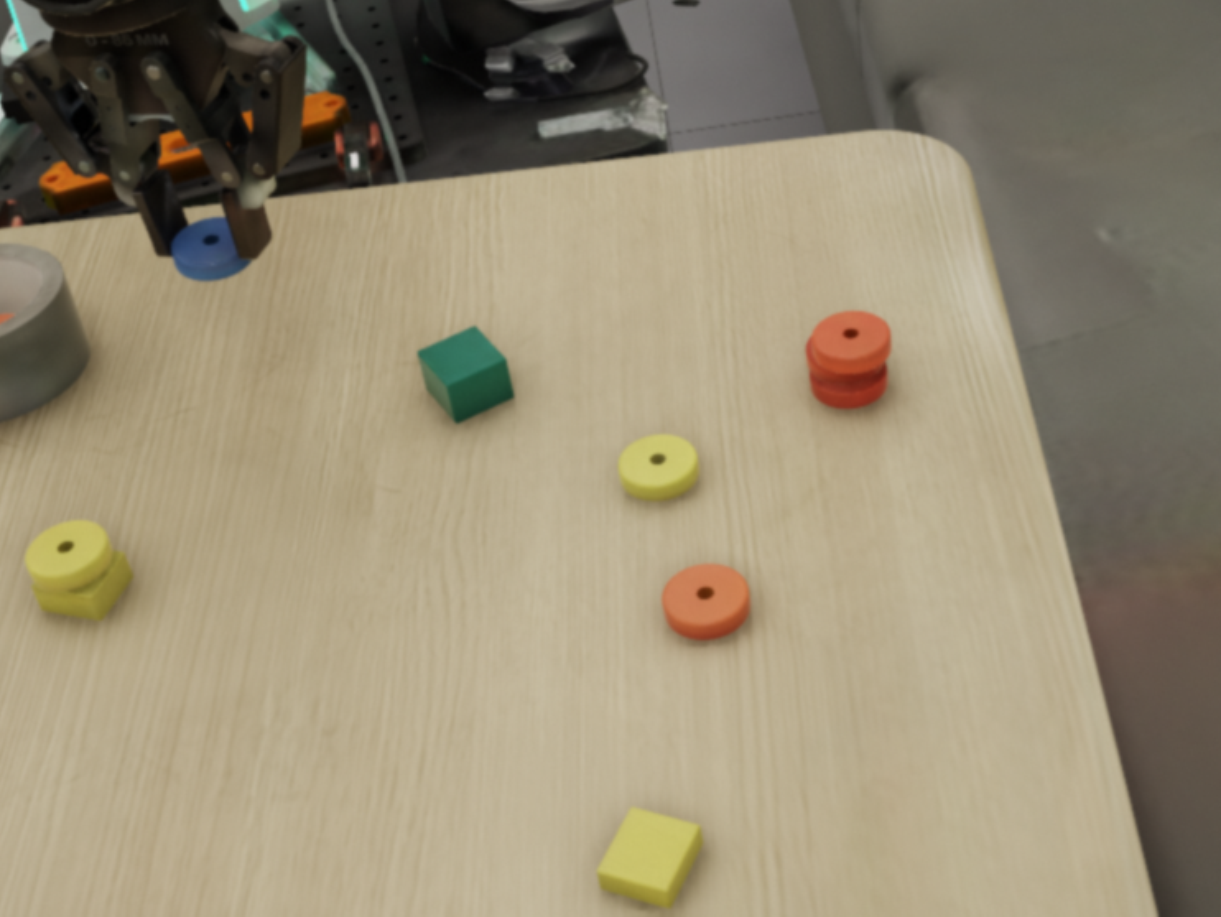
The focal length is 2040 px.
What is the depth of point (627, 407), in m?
0.973
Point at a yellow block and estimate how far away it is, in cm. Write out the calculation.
Location: (91, 595)
Edge pixels: (45, 610), (133, 574)
Span in the image = √((133 − 45)² + (610 − 574)²) = 95 px
Physical span ≈ 4.1 cm
Depth = focal length × physical span ÷ span in the image = 2040 × 4.1 ÷ 95 = 88.0 cm
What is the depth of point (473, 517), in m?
0.925
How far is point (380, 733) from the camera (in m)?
0.831
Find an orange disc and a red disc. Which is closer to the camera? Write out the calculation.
Orange disc: pixel (716, 608), depth ≈ 84.8 cm
Red disc: pixel (843, 333), depth ≈ 94.6 cm
Comparison: 84.8 < 94.6
Closer to the camera: orange disc
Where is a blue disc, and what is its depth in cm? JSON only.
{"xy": [213, 244], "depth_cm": 92.2}
